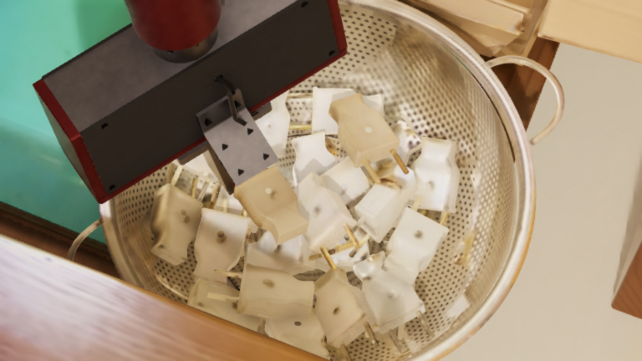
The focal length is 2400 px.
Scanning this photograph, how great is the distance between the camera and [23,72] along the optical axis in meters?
1.461

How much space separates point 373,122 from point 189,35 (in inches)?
8.94

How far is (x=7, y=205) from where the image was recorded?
1.430m

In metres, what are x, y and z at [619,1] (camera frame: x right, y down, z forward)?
(0.173, -0.104, 1.388)

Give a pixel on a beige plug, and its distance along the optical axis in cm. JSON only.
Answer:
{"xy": [259, 198], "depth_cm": 136.0}

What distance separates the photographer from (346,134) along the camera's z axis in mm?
1398

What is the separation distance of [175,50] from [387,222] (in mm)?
235

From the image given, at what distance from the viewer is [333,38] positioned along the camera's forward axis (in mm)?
1289

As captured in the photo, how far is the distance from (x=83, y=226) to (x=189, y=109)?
0.191 m

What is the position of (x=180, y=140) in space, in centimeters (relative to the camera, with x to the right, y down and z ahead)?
(-7.5, -2.1, 128.1)

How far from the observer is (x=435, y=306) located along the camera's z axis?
1.403m

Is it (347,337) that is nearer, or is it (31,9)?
(347,337)

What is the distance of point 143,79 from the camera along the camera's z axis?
4.043 ft

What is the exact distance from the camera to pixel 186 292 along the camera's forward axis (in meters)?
1.402

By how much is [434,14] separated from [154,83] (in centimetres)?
24.0

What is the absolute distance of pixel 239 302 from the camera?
1369 mm

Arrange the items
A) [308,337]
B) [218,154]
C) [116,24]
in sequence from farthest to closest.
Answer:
[116,24], [308,337], [218,154]

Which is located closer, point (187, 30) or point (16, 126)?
point (187, 30)
